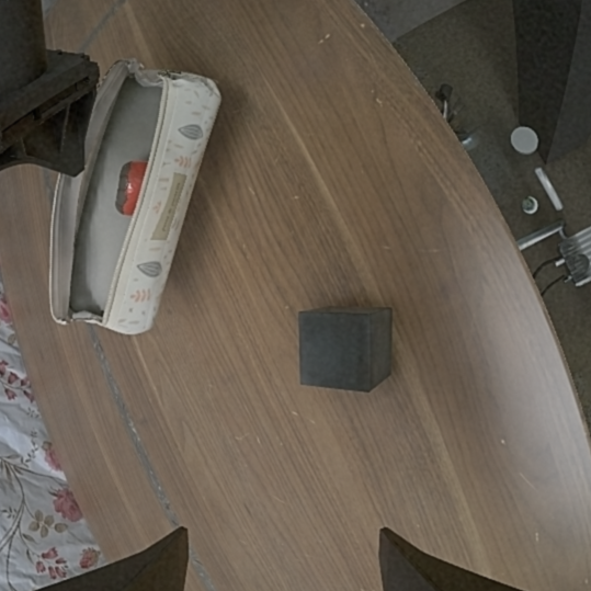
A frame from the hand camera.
Operator: How much does the wrist need to advance for the fingertips to be even with the pencil case near (87,282)? No need to be exact.
Robot: 17 cm
Operator: How much does the wrist need to advance for the fingertips to be even with the dark gray block? No need to be exact.
Robot: 14 cm
Operator: How much does the wrist need to advance for the fingertips to be even with pixel (410,105)? No need to be exact.
Robot: 10 cm
Operator: How much does the wrist need to advance for the fingertips to be even with pixel (264,365)? No need to be exact.
Robot: 23 cm
